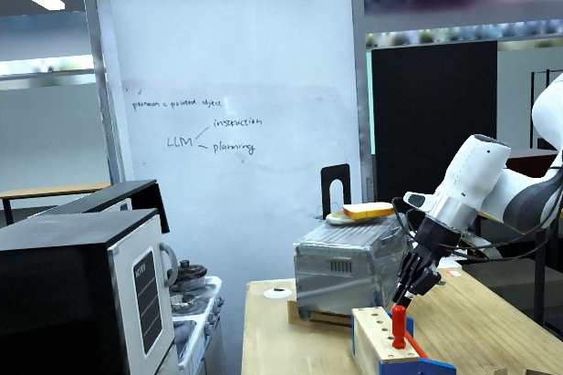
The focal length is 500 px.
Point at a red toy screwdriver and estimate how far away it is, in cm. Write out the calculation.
Position in the image: (397, 315)
Edge pixels: (399, 305), (399, 349)
Size in pixels = 349 - 305 = 44 px
Physical size ≈ 8.3 cm
Distance from the camera = focal length · physical size / size in pixels = 500 · 8.3 / 44 = 94.3 cm
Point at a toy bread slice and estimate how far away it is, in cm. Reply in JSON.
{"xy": [354, 213], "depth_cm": 136.6}
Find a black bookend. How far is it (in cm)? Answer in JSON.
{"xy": [338, 173], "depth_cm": 149.8}
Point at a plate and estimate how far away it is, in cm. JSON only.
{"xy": [344, 220], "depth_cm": 137.3}
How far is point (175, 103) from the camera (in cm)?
197.9
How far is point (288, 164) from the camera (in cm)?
211.8
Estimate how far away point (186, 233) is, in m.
2.08
